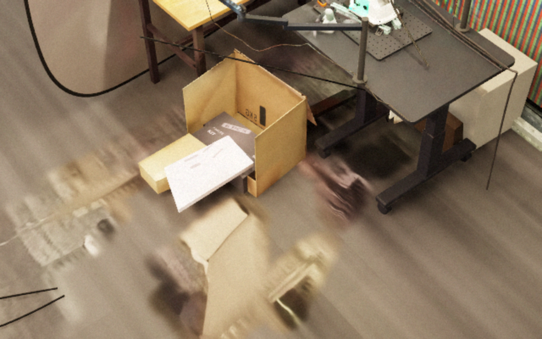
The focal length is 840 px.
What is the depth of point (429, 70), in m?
3.414
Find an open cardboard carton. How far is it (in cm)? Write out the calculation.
Location: (285, 108)
Endpoints: (204, 73), (297, 163)
Size in pixels = √((297 − 204)² + (163 − 73)²) = 129 px
True size ≈ 60.7 cm
Depth = focal length × true size ÷ size in pixels = 840 × 60.7 ÷ 129 = 395.3 cm
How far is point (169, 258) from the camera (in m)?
3.673
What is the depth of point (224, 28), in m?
4.702
